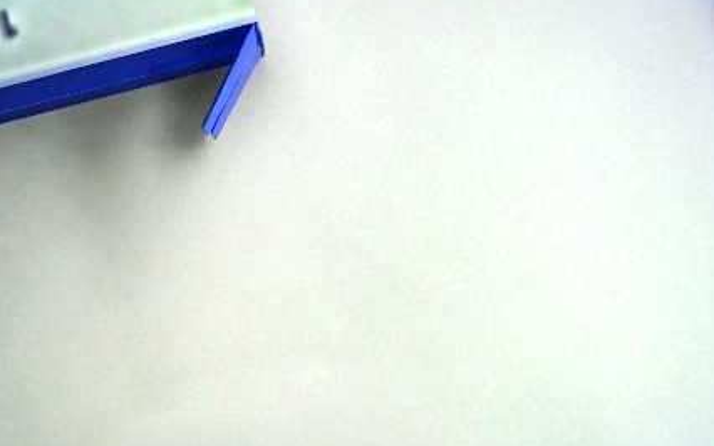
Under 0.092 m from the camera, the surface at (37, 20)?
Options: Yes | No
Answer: No
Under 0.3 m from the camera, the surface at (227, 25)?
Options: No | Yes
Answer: Yes
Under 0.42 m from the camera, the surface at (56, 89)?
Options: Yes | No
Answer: Yes
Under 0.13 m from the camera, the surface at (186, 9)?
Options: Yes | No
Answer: No
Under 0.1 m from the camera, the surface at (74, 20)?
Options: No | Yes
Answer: No
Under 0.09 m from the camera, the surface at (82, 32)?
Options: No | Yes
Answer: No
